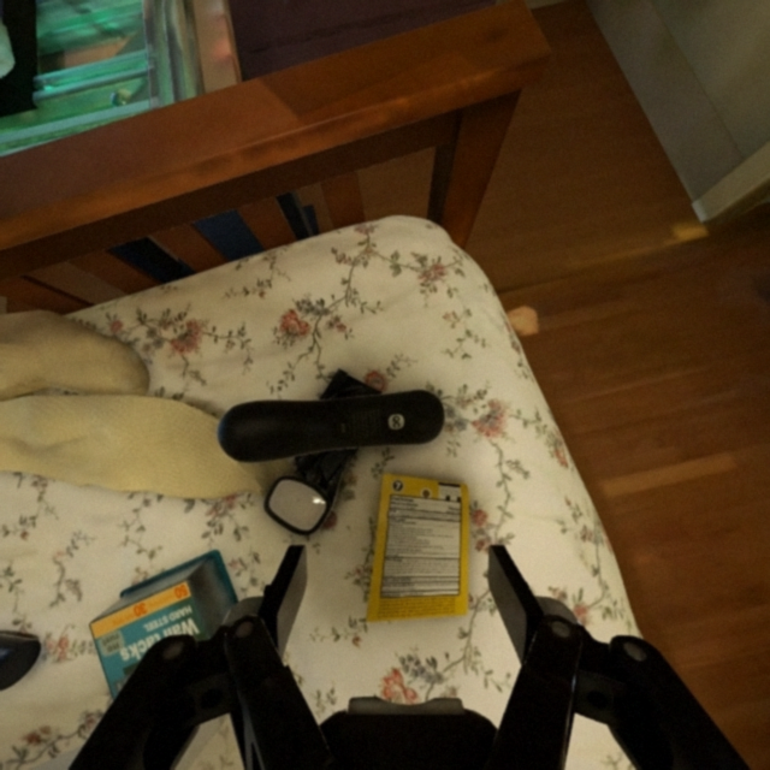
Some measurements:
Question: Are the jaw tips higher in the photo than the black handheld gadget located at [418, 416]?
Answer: no

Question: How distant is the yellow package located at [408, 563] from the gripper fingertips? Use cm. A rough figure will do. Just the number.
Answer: 12

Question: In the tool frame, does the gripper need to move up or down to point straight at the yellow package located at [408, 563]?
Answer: down

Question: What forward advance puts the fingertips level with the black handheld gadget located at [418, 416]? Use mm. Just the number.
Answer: 111

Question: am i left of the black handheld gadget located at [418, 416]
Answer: yes

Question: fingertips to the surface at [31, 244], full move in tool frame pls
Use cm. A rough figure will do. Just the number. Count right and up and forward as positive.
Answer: -32, 19, 14

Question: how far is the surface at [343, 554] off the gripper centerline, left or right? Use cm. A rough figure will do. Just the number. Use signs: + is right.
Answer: -4

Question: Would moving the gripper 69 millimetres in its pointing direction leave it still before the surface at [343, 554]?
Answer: yes

